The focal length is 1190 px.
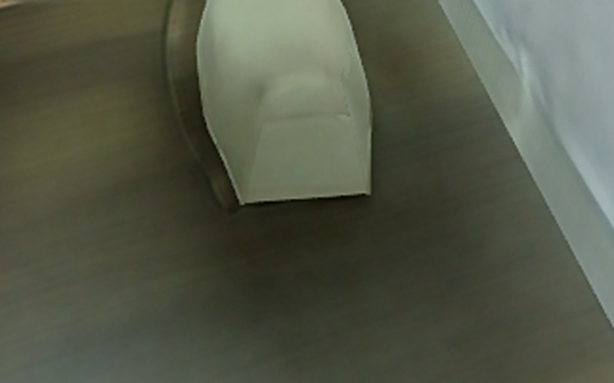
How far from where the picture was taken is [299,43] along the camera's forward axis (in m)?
0.517

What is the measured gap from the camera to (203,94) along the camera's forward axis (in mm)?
550

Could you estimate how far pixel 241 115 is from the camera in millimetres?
512

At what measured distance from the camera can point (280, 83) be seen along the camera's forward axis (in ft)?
1.638

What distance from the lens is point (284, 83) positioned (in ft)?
1.639

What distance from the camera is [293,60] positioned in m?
0.508

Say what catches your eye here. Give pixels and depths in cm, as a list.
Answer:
- beige shoe tree [312,127]: 49.4 cm
